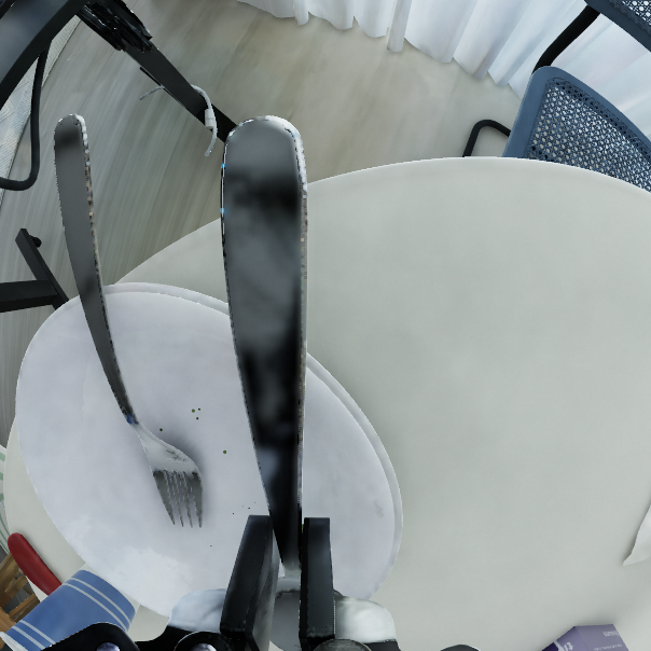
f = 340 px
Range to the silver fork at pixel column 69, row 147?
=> Approx. 7.0 cm
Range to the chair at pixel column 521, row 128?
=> Approx. 39.7 cm
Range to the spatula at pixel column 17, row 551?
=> Approx. 19.4 cm
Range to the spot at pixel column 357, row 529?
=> Approx. 12.6 cm
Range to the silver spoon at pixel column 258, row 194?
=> Approx. 4.8 cm
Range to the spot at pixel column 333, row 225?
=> Approx. 13.7 cm
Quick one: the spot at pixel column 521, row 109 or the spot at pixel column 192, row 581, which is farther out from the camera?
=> The spot at pixel column 521, row 109
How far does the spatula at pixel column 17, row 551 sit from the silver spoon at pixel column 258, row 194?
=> Approx. 44.2 cm
